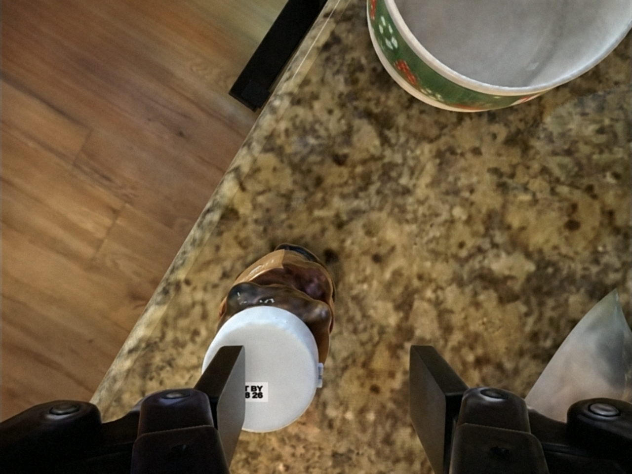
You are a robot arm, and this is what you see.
extra depth of the spot at [578, 54] over the spot at [205, 445]: 16.9 cm
farther from lens, the spot at [365, 163] or the spot at [84, 302]: The spot at [84, 302]
the spot at [80, 336] distance to camera: 120.6 cm
estimated depth of the spot at [93, 150]: 116.3 cm
the spot at [202, 192] camera distance: 117.3 cm
